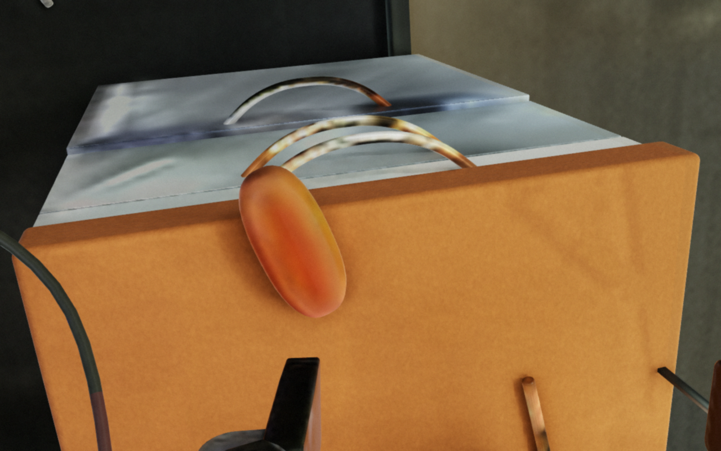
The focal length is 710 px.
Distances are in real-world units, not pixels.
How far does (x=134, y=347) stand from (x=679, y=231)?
328 mm

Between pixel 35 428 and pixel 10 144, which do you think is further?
pixel 35 428

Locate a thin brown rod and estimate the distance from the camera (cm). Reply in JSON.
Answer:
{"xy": [534, 414], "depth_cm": 45.3}

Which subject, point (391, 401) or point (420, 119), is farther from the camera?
point (420, 119)

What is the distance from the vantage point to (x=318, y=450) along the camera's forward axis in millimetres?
152

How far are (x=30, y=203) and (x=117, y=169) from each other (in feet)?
1.47

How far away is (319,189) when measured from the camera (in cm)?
40.8

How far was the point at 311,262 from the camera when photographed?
362mm

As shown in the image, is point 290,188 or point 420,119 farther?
point 420,119

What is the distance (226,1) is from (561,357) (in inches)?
23.97

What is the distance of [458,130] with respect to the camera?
547mm

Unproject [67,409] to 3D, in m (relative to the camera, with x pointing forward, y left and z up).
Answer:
(0.379, 0.155, -0.098)

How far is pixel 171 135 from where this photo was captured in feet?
1.86

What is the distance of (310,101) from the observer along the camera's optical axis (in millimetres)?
662

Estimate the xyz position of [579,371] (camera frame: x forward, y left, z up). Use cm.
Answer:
(46.0, -14.1, -9.4)

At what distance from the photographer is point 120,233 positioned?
14.20 inches

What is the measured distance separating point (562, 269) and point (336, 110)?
265 millimetres

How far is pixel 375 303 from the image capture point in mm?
405
